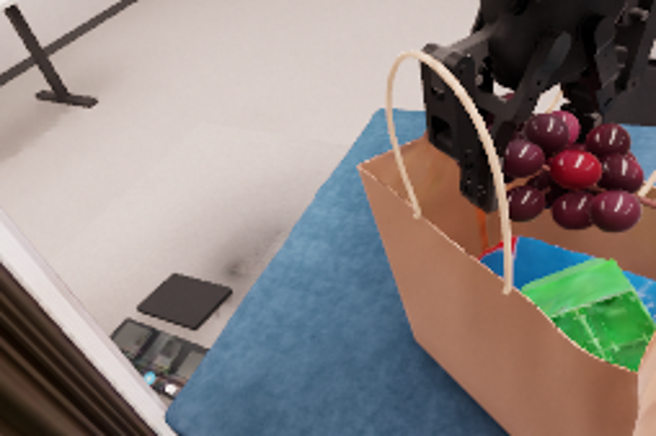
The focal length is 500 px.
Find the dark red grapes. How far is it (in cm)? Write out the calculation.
Location: (533, 148)
Edge pixels: (590, 226), (596, 127)
Size in pixels = sqrt((596 - 590)^2 + (226 - 127)^2) = 99 px
Actual size ≈ 5.4 cm
Depth = focal length * actual size / size in pixels = 500 * 5.4 / 99 = 27.3 cm
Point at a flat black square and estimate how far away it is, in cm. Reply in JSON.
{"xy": [176, 297], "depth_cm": 161.5}
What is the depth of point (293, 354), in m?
0.54
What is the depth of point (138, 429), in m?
0.82
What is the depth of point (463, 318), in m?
0.36
